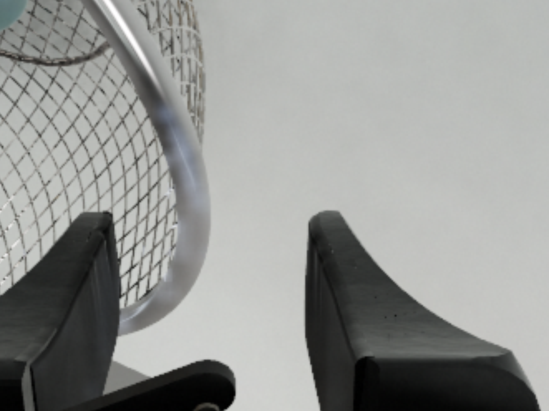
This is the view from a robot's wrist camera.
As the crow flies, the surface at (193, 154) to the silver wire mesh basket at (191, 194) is 1 cm.
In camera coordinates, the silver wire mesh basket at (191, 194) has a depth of 19 cm.
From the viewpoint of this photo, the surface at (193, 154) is 18 cm away.
